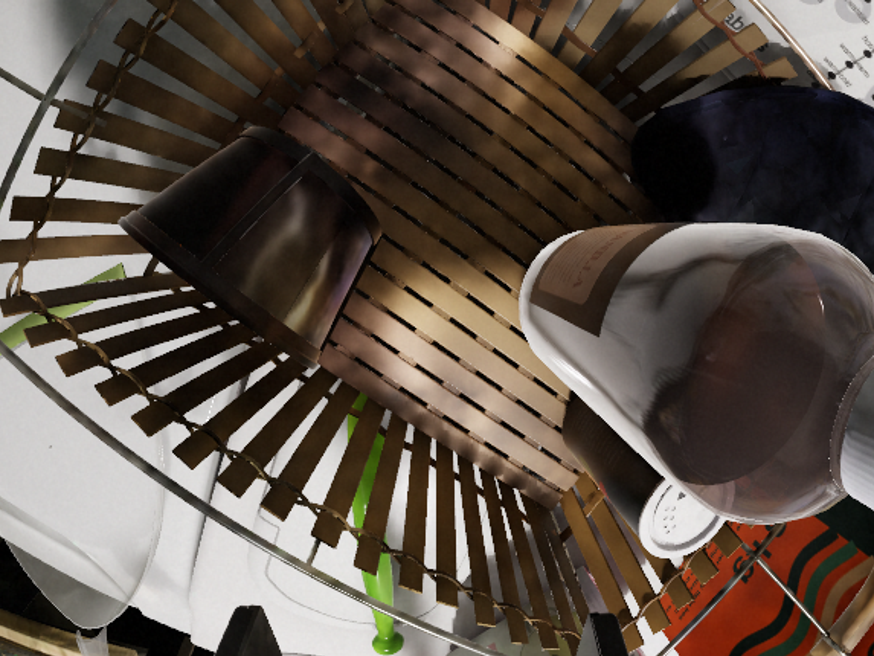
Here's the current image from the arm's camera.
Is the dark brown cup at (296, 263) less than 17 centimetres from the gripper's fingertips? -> Yes
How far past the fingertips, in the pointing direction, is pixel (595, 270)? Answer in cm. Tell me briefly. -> About 6.2 centimetres.
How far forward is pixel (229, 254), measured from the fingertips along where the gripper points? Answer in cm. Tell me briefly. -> Looks like 5.2 centimetres.
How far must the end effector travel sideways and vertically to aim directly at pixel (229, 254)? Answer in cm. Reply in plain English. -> 5.6 centimetres to the left and 7.7 centimetres up, then it's aligned.
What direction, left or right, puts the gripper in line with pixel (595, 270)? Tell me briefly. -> Right.
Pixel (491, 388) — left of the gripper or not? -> No
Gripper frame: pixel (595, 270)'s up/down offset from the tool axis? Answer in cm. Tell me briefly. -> That's 6.9 centimetres up, gripper frame.
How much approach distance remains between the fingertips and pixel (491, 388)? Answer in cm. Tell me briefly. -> 13.2 centimetres along the approach axis.
